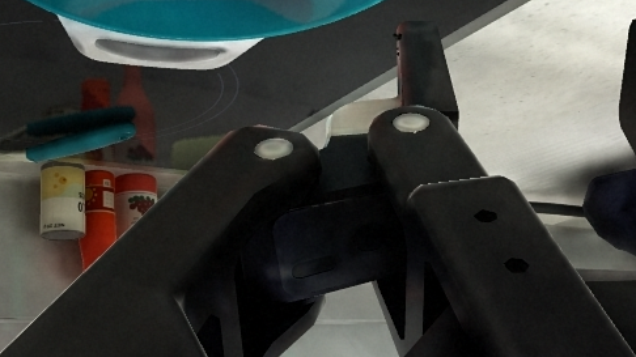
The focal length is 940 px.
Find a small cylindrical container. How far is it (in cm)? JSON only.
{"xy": [54, 208], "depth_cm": 62.3}
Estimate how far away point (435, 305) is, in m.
0.107
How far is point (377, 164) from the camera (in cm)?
12.3
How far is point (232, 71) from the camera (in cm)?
50.3
